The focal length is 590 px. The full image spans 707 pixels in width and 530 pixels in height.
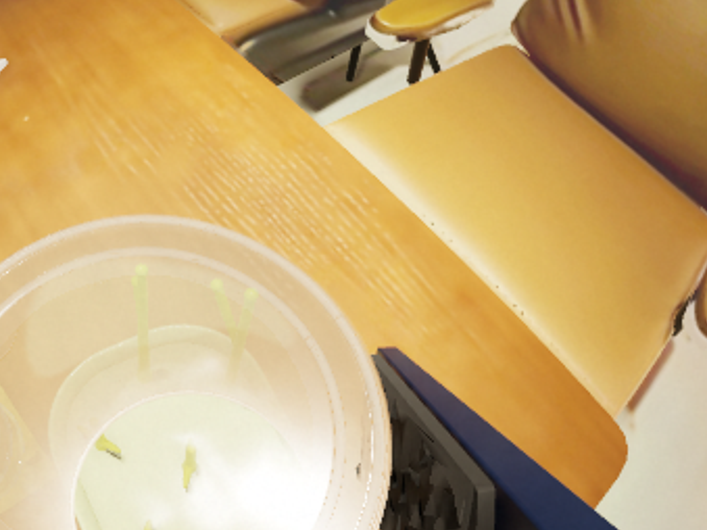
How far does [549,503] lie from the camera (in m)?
0.050

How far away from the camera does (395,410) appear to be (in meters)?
0.084

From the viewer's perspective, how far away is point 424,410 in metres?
0.076

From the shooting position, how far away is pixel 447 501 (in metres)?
0.062

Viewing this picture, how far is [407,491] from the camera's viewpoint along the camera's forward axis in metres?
0.077

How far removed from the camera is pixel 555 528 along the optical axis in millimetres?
45

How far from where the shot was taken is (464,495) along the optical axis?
0.057 m
